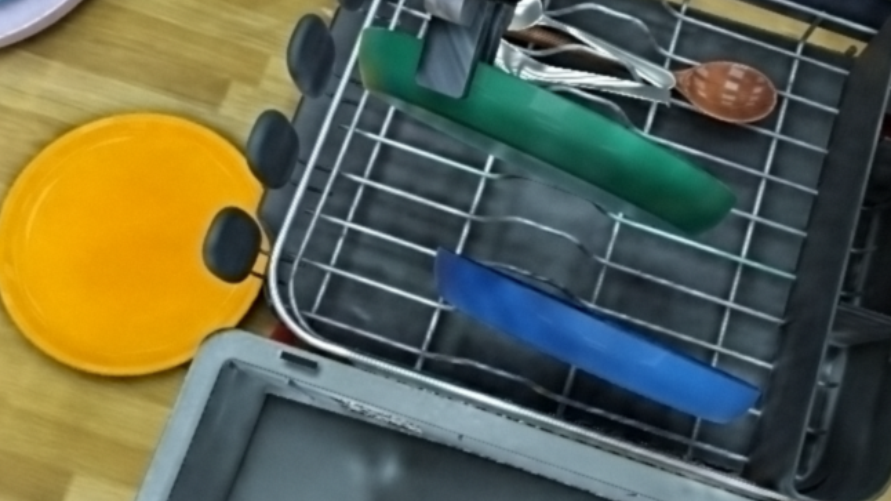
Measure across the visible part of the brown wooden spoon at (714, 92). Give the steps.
Actual span ≈ 6.3 cm
Opposite edges: (680, 92), (776, 92)
Span in the image = 776 - 680 = 96 px
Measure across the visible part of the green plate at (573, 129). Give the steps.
Actual span ≈ 16.6 cm
Opposite edges: (358, 49), (725, 216)
Span in the image = √((725 - 358)² + (216 - 49)²) = 403 px
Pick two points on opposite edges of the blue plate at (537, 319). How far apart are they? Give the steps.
Actual span ≈ 16.4 cm
Opposite edges: (434, 272), (745, 411)
Span in the image = √((745 - 434)² + (411 - 272)²) = 341 px
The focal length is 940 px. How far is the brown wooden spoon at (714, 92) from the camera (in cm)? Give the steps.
Depth = focal length × actual span / span in the image = 940 × 6.3 / 96 = 61.7 cm
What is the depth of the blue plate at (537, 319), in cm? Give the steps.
Depth = focal length × actual span / span in the image = 940 × 16.4 / 341 = 45.2 cm
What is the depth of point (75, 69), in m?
0.653
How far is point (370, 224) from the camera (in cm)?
61.9
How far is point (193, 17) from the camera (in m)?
0.668
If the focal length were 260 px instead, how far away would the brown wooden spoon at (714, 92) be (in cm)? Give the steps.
Depth = focal length × actual span / span in the image = 260 × 6.3 / 96 = 17.1 cm
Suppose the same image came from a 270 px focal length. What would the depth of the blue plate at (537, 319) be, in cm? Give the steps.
Depth = focal length × actual span / span in the image = 270 × 16.4 / 341 = 13.0 cm
